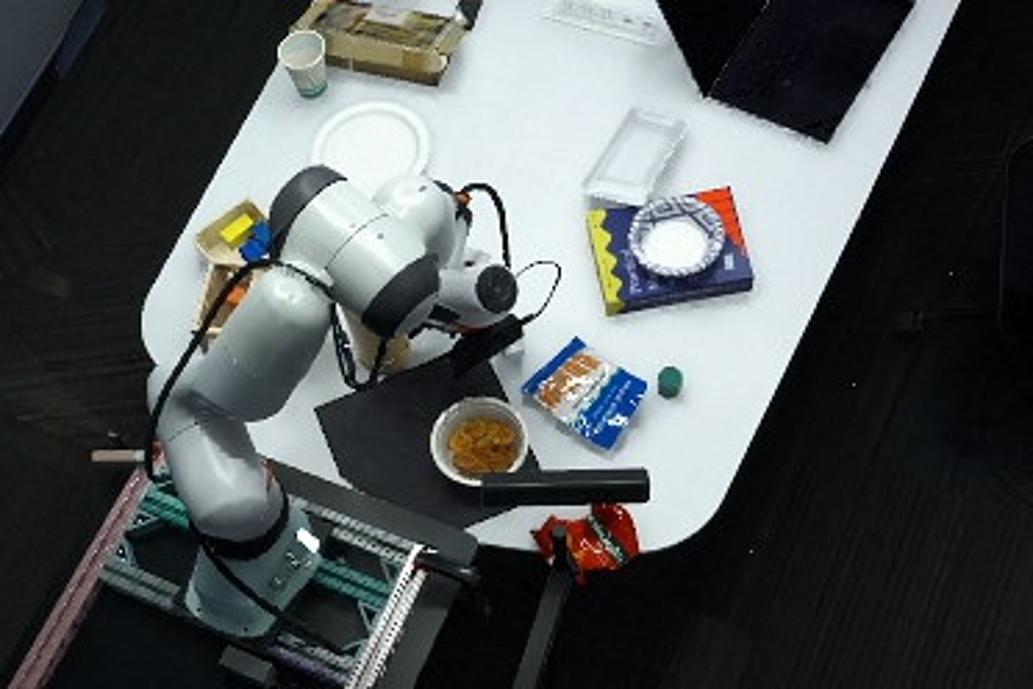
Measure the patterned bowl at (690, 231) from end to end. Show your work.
Actual size ≈ 15.5 cm
Opposite edges: (627, 236), (724, 236)
Size in pixels = 724 − 627 = 97 px
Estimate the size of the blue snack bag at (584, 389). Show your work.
Actual size ≈ 17.3 cm
Opposite edges: (544, 364), (630, 419)
Size in pixels = √((630 − 544)² + (419 − 364)²) = 102 px
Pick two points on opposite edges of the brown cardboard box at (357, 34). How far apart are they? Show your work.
Actual size ≈ 31.6 cm
Opposite edges: (294, 22), (452, 54)
Size in pixels = √((452 − 294)² + (54 − 22)²) = 161 px
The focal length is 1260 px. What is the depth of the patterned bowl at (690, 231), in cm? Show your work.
Distance = focal length × actual size ÷ size in pixels = 1260 × 15.5 ÷ 97 = 201.3 cm
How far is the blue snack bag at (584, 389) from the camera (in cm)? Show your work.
Distance = focal length × actual size ÷ size in pixels = 1260 × 17.3 ÷ 102 = 213.7 cm
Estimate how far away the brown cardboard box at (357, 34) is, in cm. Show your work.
Distance = focal length × actual size ÷ size in pixels = 1260 × 31.6 ÷ 161 = 247.3 cm
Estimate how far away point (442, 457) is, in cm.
201.0
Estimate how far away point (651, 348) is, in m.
2.073
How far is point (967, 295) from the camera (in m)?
2.819
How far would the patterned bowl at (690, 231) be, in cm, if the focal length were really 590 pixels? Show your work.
Distance = focal length × actual size ÷ size in pixels = 590 × 15.5 ÷ 97 = 94.3 cm
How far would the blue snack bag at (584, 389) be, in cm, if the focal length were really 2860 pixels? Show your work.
Distance = focal length × actual size ÷ size in pixels = 2860 × 17.3 ÷ 102 = 485.1 cm
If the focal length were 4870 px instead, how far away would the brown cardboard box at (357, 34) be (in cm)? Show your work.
Distance = focal length × actual size ÷ size in pixels = 4870 × 31.6 ÷ 161 = 955.9 cm
